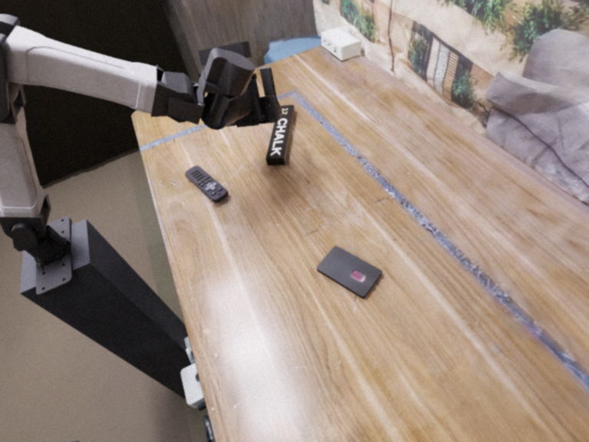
[request] Please report the distance between the lens and the black card holder seen at <364, 279>. (Unit: centimetres)
[reply] About 59.3 cm
[request] How far do you reckon point <124, 328> is from the black tv remote seen at <212, 186> in centimetres?
[reply] About 45.9 cm
[request] Say which is nearer to the lens: the black box seen at <282, 133> or the white box seen at <338, 37>.
[reply] The black box
[request] Depth-wise, the black tv remote seen at <212, 186> or point <303, 430>: which comes first?
[reply] Point <303, 430>
[request] What's the depth of point <124, 328> in this frame in centimetres?
[reply] About 90.6 cm
[request] Camera distance of point <110, 321> in centimetres?
[reply] About 86.5 cm
